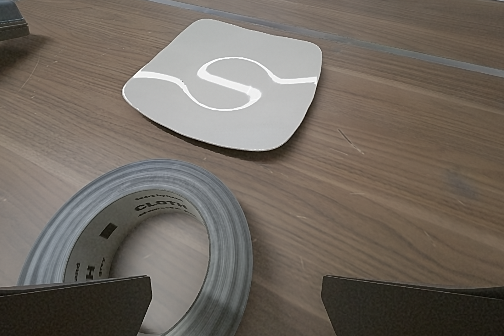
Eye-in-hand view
Input: How should I move — left/right, up/down — so the gripper aims at the white plate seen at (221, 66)? In millimeters, please.
Output: left: 22 mm and up: 115 mm
Input: How far in the gripper's pointing direction does the blue box seen at (16, 30) lie beyond the fingertips? In millimeters, please.
Output: 265 mm
Input: What is the remaining forward travel for the fingers to reach the white plate? In millimeters, please.
Output: 249 mm
Input: how much left or right till im lined up with the grey tape seen at (87, 231)
In millimeters, please.
Output: left: 98 mm
Input: What left/right and up/down correction puts the blue box seen at (16, 30) dead ahead of the jaws? In millimeters, please.
Output: left: 313 mm and up: 164 mm
Input: Should the jaws be shifted right to match up with the surface at (207, 132)?
Output: nope
